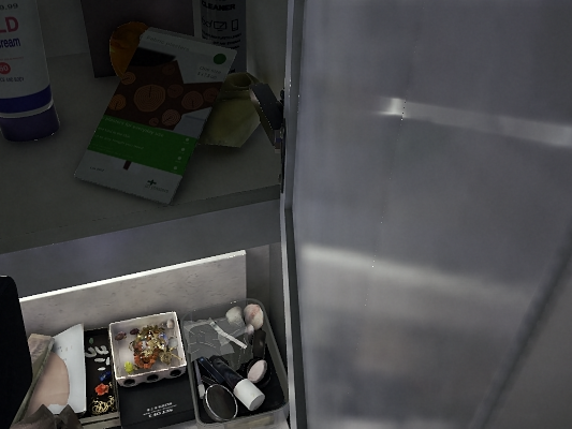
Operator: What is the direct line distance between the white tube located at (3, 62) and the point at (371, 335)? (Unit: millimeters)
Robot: 525 millimeters
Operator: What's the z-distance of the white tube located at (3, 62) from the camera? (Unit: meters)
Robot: 0.563 meters
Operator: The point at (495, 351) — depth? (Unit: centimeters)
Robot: 6.9 centimeters
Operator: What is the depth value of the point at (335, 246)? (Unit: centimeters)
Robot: 24.7 centimeters
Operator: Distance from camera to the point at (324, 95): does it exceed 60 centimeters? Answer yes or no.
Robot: No
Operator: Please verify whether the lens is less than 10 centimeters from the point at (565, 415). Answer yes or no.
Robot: Yes
